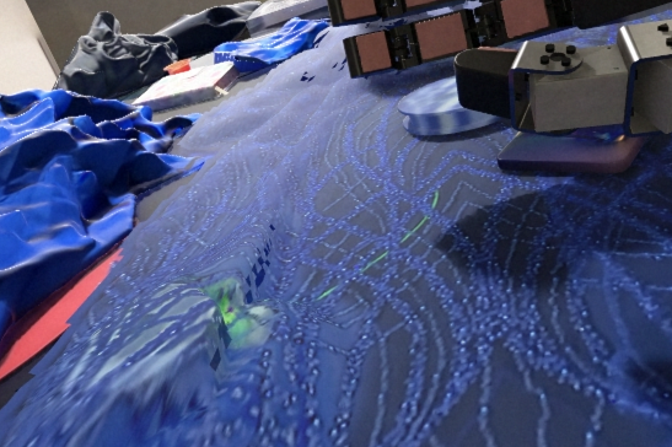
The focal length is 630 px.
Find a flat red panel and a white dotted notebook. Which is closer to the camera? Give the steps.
Flat red panel: pixel (11, 353), depth ≈ 41.9 cm
White dotted notebook: pixel (199, 84), depth ≈ 94.2 cm
Compare the depths: 41.9 < 94.2
Closer: flat red panel
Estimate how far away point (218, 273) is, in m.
0.35
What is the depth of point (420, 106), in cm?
53.2
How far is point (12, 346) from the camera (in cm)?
42.6
